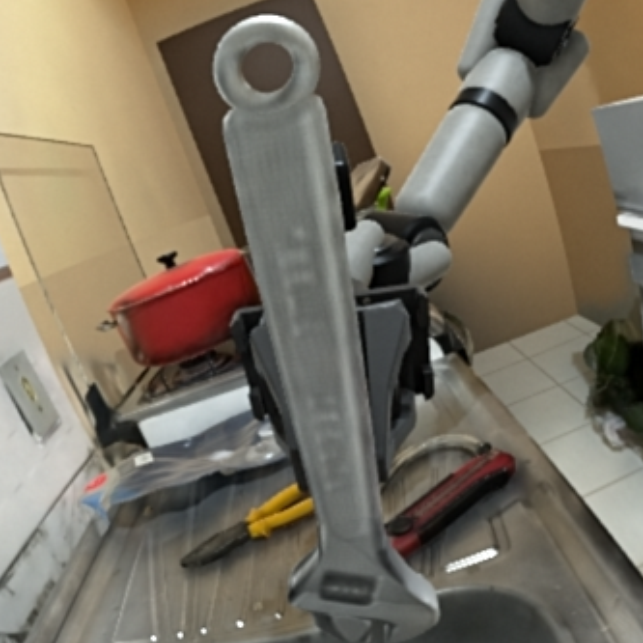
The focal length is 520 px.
Which is closer: the silver adjustable wrench at (x=302, y=323), the clear plastic bag at (x=138, y=479)?
silver adjustable wrench
Estimate how far the clear plastic bag at (x=138, y=479) lies from the grey wall socket at (x=29, y=396) in the physical scene. (in mm) Digits only.
191
Compare the point at (x=37, y=431) with the point at (x=35, y=587): which one is closer to the camera?
point at (x=35, y=587)
Work out whether the point at (x=323, y=564) or the grey wall socket at (x=29, y=396) is the more distant one.
grey wall socket at (x=29, y=396)
